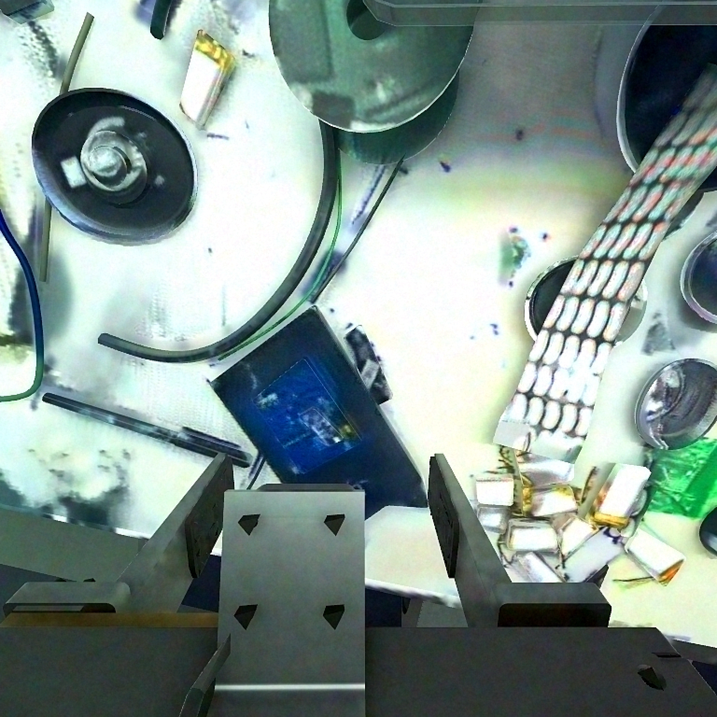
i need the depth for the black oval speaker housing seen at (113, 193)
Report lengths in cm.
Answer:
approximately 22.5 cm
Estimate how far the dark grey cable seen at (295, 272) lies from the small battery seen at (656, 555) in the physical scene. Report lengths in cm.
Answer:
approximately 29.3 cm
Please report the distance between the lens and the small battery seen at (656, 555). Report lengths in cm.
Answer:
approximately 25.0 cm
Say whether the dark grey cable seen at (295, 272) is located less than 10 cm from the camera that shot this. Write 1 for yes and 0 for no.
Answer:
0
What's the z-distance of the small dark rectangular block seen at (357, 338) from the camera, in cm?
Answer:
approximately 23.6 cm
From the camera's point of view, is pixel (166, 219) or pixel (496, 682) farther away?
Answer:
pixel (166, 219)
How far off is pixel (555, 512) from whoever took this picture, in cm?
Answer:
approximately 24.6 cm
